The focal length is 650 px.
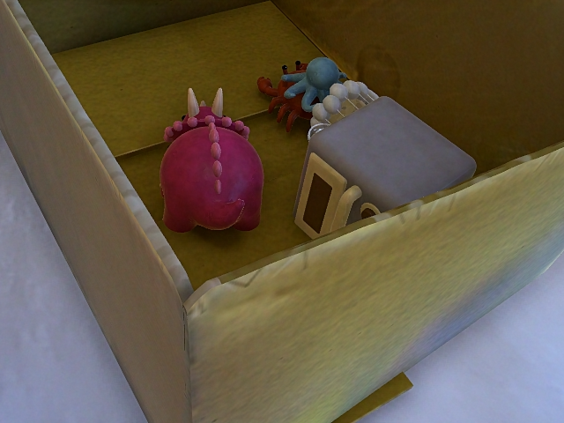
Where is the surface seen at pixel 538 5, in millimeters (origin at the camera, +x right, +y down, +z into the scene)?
(76, -61, 191)

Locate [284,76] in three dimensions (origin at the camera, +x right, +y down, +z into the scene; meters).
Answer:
(0.001, -0.052, 0.251)

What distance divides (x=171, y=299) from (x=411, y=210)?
0.05 meters

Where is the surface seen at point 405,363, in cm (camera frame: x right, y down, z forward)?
(3.6, 4.5, 19.0)

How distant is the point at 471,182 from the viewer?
124 mm

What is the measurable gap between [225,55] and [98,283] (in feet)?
0.47

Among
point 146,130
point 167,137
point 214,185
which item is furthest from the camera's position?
point 146,130

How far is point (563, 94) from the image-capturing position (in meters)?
0.19

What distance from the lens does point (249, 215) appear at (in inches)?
8.00

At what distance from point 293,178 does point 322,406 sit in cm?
8.7

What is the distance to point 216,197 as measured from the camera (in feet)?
0.63

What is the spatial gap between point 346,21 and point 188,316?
198 mm

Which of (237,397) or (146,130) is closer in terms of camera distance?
(237,397)

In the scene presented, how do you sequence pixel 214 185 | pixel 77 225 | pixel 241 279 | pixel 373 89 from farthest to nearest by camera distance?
pixel 373 89, pixel 214 185, pixel 77 225, pixel 241 279

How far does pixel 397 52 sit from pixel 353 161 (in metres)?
0.08

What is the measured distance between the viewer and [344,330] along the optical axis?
0.14m

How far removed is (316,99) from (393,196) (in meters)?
0.08

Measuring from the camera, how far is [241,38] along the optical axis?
0.946 feet

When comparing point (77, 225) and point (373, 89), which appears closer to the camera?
point (77, 225)

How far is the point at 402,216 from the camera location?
0.387 feet

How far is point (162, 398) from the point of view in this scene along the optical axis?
0.15 meters

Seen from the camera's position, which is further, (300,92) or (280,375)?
(300,92)

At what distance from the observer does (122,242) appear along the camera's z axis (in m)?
0.13
